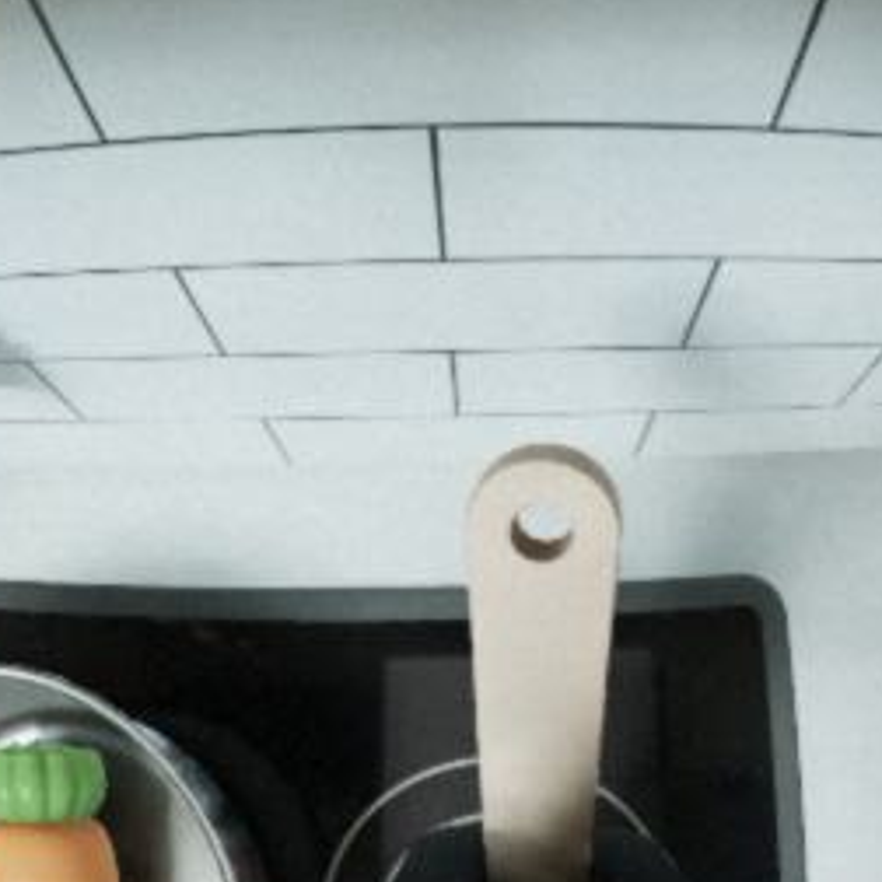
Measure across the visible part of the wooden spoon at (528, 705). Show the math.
True size: about 1.7 cm
Opposite edges: (476, 705), (605, 705)
Apparent size = 605 - 476 = 129 px
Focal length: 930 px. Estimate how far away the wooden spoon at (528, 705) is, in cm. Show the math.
Depth = focal length * true size / apparent size = 930 * 1.7 / 129 = 12.3 cm
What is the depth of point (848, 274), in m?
0.169
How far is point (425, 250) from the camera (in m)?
0.158
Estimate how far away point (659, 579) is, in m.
0.246
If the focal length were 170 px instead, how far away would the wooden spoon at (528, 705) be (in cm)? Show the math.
Depth = focal length * true size / apparent size = 170 * 1.7 / 129 = 2.2 cm
